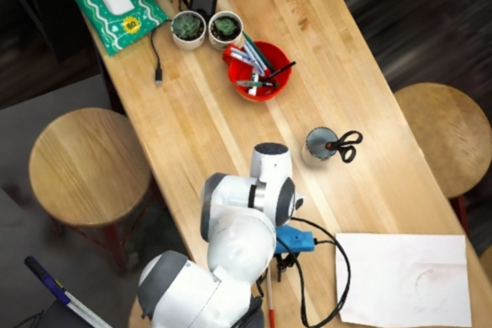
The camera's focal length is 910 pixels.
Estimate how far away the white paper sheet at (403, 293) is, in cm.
206.5
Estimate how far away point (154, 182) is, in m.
2.698
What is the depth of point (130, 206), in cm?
242.0
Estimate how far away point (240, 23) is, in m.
2.155
